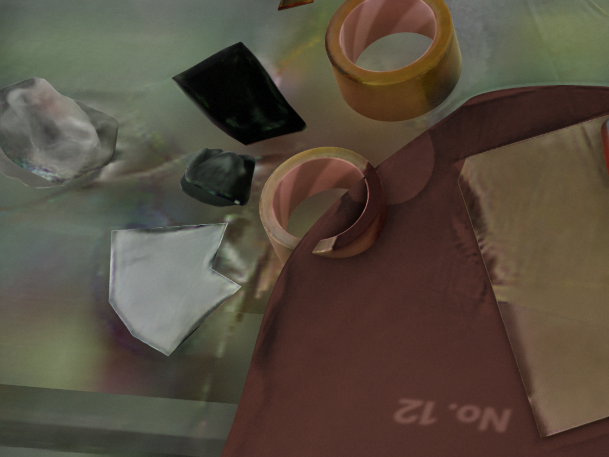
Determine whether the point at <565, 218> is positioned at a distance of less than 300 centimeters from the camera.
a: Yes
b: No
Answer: a
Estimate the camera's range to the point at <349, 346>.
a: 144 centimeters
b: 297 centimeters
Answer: a
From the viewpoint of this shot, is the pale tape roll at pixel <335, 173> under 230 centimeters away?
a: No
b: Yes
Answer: b
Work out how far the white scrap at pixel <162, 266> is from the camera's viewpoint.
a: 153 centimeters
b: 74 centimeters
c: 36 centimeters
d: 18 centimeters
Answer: a
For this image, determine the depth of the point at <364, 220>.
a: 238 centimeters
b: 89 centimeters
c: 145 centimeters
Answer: c
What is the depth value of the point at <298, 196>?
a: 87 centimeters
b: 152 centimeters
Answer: b
